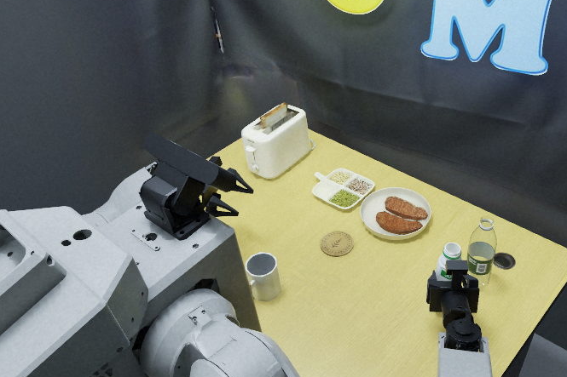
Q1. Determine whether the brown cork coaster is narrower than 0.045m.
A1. no

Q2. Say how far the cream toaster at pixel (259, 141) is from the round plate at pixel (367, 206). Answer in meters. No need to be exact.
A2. Straight line: 0.4m.

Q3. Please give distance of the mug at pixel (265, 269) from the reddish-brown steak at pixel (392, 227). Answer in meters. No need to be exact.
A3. ~0.4m

